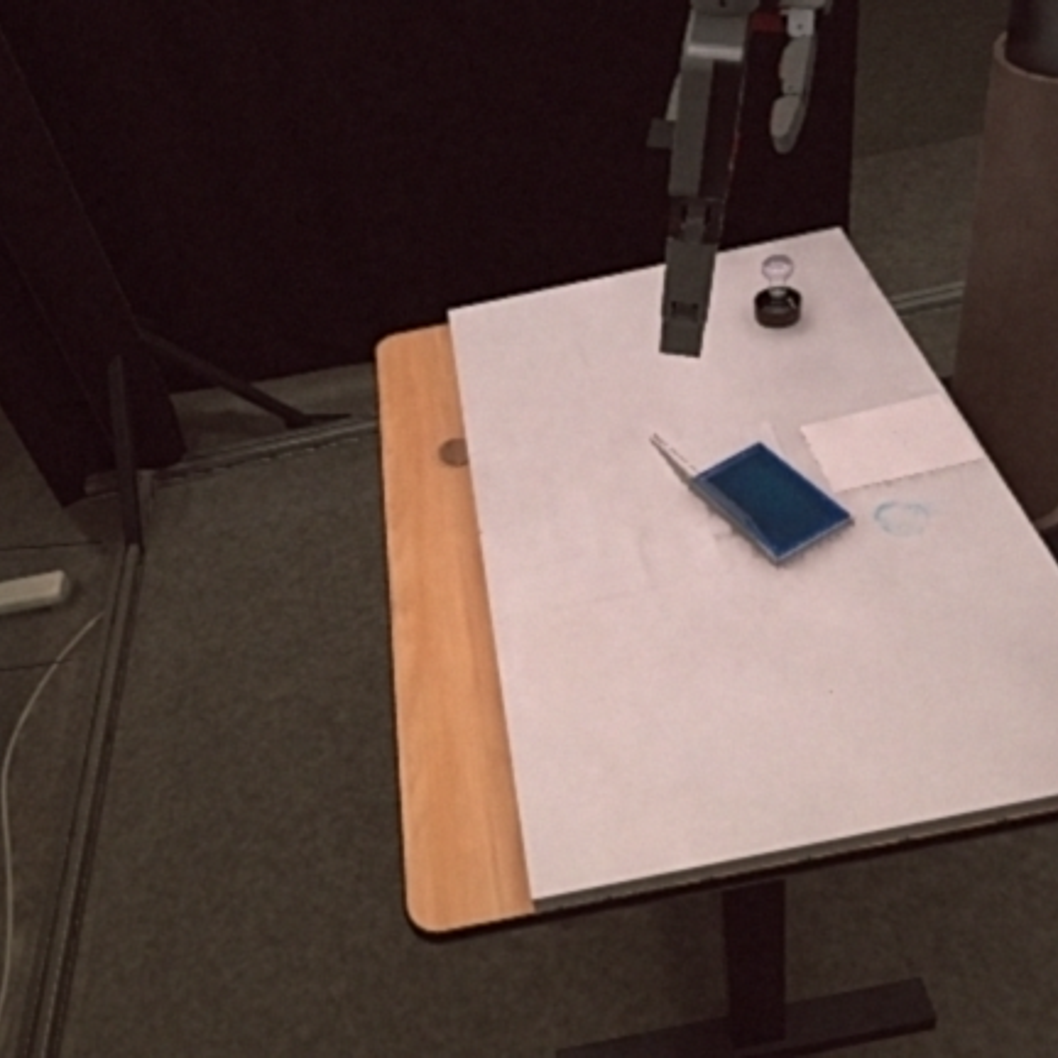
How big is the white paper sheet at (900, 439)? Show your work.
Real size ≈ 14.7 cm
Endpoints: (815, 459), (961, 426)
Size in pixels = sqrt((961 - 815)^2 + (459 - 426)^2) = 150 px
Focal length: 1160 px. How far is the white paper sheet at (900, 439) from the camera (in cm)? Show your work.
Distance from the camera = focal length * real size / size in pixels = 1160 * 14.7 / 150 = 113.7 cm
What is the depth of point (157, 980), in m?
1.510
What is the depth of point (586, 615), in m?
1.044
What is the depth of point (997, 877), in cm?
143.7
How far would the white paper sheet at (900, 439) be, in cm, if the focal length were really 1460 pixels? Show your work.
Distance from the camera = focal length * real size / size in pixels = 1460 * 14.7 / 150 = 143.1 cm
